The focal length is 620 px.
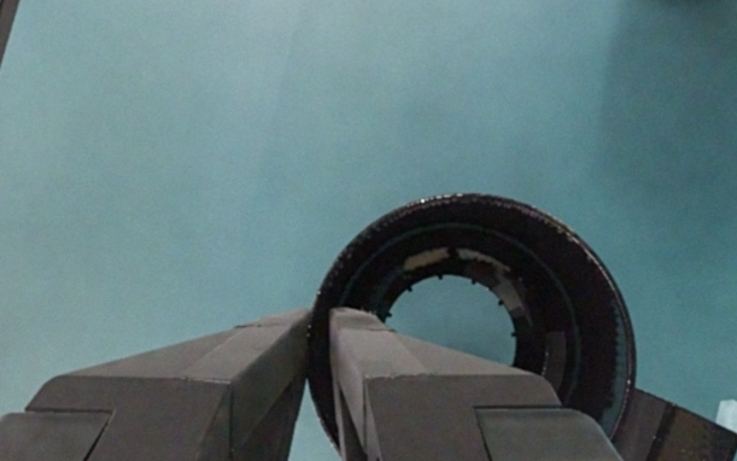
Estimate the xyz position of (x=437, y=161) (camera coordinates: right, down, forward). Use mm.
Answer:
(27, -27, 245)

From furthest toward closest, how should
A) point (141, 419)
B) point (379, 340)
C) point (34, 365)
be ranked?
point (34, 365) → point (379, 340) → point (141, 419)

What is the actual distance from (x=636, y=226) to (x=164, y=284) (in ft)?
0.606

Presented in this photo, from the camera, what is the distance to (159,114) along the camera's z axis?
9.88 inches

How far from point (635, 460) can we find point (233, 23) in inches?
8.39

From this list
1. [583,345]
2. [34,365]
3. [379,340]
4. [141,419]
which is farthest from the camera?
[34,365]

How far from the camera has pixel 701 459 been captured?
13.4 centimetres

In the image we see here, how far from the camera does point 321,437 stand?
234 mm

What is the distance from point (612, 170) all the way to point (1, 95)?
0.822ft

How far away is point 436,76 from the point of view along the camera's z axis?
9.83 inches

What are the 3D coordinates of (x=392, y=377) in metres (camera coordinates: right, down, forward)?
(0.003, 0.019, 0.081)

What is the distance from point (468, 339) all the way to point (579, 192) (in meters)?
0.071

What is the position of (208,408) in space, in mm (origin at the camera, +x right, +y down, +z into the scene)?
(-19, 21, 73)

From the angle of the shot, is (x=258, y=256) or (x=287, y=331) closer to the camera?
(x=287, y=331)

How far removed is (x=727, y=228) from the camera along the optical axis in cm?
24.0

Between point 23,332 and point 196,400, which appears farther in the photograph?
point 23,332

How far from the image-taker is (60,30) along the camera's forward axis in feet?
0.841

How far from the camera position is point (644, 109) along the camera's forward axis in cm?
24.6

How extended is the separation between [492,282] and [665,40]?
13.6 cm

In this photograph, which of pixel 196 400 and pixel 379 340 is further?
pixel 379 340

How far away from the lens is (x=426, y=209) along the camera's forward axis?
5.87 inches

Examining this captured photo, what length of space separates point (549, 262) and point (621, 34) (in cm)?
12.7

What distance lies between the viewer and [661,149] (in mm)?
244
